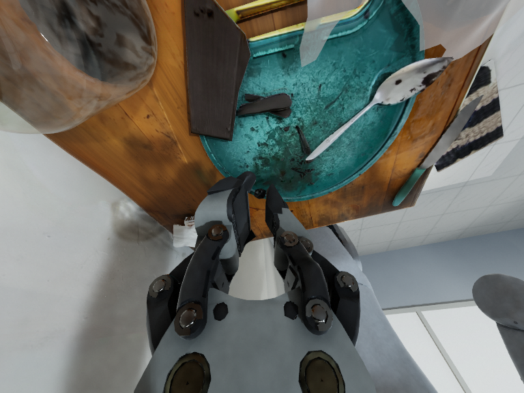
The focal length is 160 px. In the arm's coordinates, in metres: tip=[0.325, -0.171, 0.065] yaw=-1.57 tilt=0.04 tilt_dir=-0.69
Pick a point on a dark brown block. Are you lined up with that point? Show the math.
Dark brown block: pixel (212, 38)
Going straight down, the gripper lands at: (257, 125)
Offset right in the image ≈ -0.043 m
Offset up in the image ≈ 0.093 m
Image right, in the arm's axes = (cos(yaw), sin(yaw)) = (cos(-1.57), sin(-1.57)) = (0.001, -1.000)
Image up, in the arm's axes = (-sin(yaw), cos(yaw)) = (1.000, 0.001)
Move = offset right × image right + offset up × image up = -0.043 × (0.001, -1.000) + 0.093 × (1.000, 0.001) = (0.093, 0.043) m
New position = tip + move = (0.325, -0.171) + (0.093, 0.043) = (0.418, -0.128) m
Length of the move = √(0.093² + 0.043²) = 0.102 m
Lined up (within 0.02 m)? 0.102 ≥ 0.02, so no
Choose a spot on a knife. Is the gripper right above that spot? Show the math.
Knife: pixel (430, 159)
Going straight down, the gripper lands at: (257, 125)
Offset right in the image ≈ 0.318 m
Offset up in the image ≈ -0.068 m
Image right, in the arm's axes = (cos(yaw), sin(yaw)) = (cos(-1.57), sin(-1.57)) = (0.001, -1.000)
Image up, in the arm's axes = (-sin(yaw), cos(yaw)) = (1.000, 0.001)
Move = offset right × image right + offset up × image up = 0.318 × (0.001, -1.000) + (-0.068) × (1.000, 0.001) = (-0.068, -0.318) m
New position = tip + move = (0.325, -0.171) + (-0.068, -0.318) = (0.257, -0.489) m
Length of the move = √((-0.068)² + (-0.318)²) = 0.325 m
Lined up (within 0.02 m)? 0.325 ≥ 0.02, so no
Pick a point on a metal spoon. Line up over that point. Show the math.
Metal spoon: pixel (395, 84)
Going straight down, the gripper lands at: (257, 125)
Offset right in the image ≈ 0.175 m
Offset up in the image ≈ 0.050 m
Image right, in the arm's axes = (cos(yaw), sin(yaw)) = (cos(-1.57), sin(-1.57)) = (0.001, -1.000)
Image up, in the arm's axes = (-sin(yaw), cos(yaw)) = (1.000, 0.001)
Move = offset right × image right + offset up × image up = 0.175 × (0.001, -1.000) + 0.050 × (1.000, 0.001) = (0.050, -0.175) m
New position = tip + move = (0.325, -0.171) + (0.050, -0.175) = (0.375, -0.346) m
Length of the move = √(0.050² + (-0.175)²) = 0.182 m
Lined up already (within 0.02 m)? 0.182 ≥ 0.02, so no
